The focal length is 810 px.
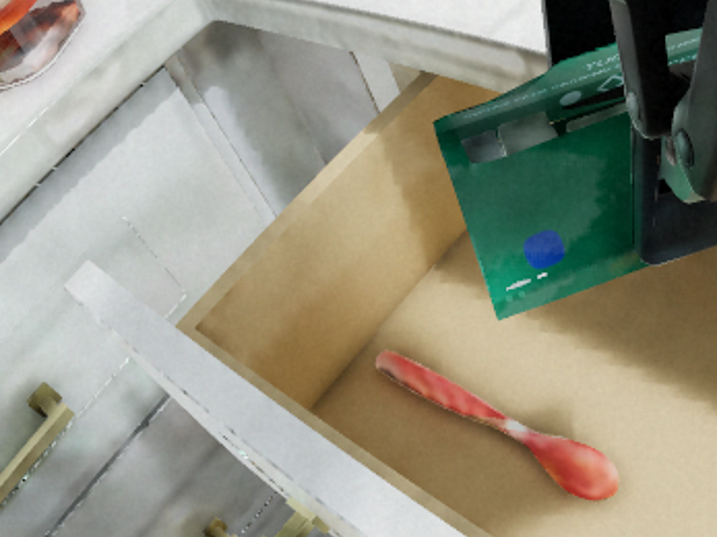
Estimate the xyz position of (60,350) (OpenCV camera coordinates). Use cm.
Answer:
(-19.8, 5.2, 50.8)

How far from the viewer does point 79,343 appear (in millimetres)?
518

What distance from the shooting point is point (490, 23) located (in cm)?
32.3

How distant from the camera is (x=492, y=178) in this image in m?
0.179

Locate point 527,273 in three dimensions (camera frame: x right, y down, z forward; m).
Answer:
(0.035, 0.001, 0.164)

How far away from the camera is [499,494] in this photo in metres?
0.407

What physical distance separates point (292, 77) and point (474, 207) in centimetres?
41.2

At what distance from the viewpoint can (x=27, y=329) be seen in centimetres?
48.5

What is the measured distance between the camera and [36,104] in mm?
431

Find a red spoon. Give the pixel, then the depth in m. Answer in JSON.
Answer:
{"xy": [575, 467], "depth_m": 0.398}

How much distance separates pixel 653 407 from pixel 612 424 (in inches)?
0.95

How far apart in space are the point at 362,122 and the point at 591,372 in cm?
23.0

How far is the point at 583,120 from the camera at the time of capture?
0.618 ft

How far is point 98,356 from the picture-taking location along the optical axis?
0.532 metres
